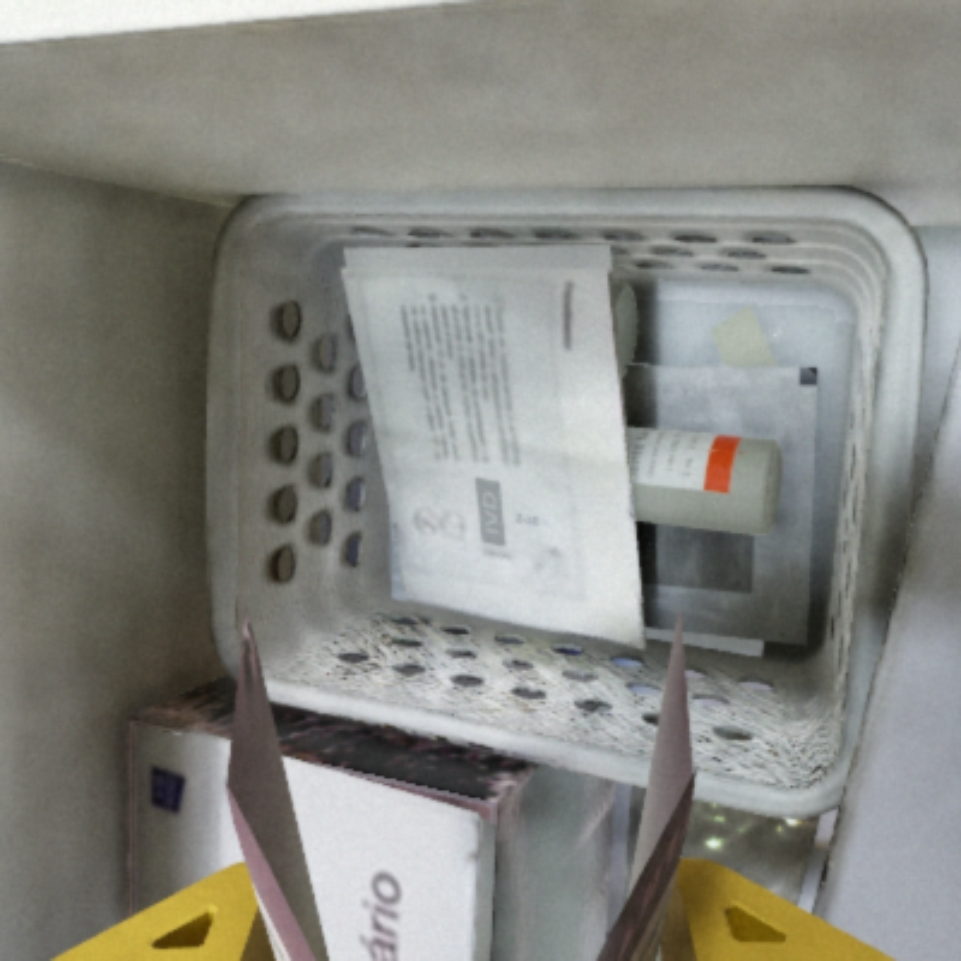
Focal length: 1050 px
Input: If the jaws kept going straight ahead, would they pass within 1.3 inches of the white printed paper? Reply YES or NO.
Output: NO
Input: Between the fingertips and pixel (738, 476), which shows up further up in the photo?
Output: pixel (738, 476)
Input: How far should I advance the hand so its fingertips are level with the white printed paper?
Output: 6.4 inches
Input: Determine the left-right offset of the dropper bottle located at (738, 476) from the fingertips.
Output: right by 2.3 inches
